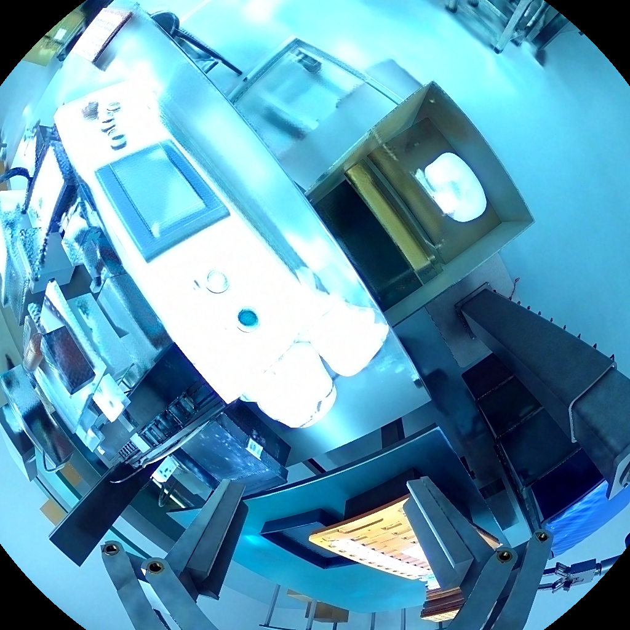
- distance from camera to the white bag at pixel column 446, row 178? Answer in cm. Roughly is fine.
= 64
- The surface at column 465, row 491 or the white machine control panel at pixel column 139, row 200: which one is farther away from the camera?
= surface at column 465, row 491
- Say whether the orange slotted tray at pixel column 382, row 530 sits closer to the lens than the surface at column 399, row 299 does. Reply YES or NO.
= YES.
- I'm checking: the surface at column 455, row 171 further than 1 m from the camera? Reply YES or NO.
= NO.
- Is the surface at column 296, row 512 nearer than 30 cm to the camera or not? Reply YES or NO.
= NO.
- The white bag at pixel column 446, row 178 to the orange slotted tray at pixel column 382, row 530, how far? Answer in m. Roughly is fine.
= 0.83
